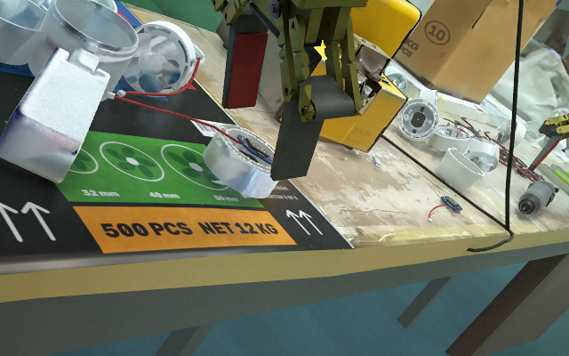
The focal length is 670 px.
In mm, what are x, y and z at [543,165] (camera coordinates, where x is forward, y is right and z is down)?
(1293, 499, -25)

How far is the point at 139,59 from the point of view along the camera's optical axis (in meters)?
0.479

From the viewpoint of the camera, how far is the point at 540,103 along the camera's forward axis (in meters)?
1.709

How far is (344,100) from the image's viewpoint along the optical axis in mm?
356

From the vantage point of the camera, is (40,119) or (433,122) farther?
(433,122)

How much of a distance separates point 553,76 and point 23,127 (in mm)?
1691

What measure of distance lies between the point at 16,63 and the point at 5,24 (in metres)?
0.031

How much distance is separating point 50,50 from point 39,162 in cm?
11.4

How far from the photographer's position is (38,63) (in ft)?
1.368

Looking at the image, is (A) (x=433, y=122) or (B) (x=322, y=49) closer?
(B) (x=322, y=49)

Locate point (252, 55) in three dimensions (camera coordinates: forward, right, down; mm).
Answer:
(437, -21, -80)

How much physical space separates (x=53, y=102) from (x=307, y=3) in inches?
5.38

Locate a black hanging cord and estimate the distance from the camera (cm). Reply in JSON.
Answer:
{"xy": [507, 182], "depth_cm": 78.3}

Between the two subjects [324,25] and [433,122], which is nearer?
[324,25]

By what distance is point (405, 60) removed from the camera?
1.193 m

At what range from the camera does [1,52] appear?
405 millimetres

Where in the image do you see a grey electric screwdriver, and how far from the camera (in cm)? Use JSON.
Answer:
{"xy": [528, 199], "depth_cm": 87.9}

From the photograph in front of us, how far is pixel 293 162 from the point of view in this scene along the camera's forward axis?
401 mm

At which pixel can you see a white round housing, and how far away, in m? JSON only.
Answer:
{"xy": [418, 109], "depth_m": 0.875}

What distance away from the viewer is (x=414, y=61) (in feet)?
3.883
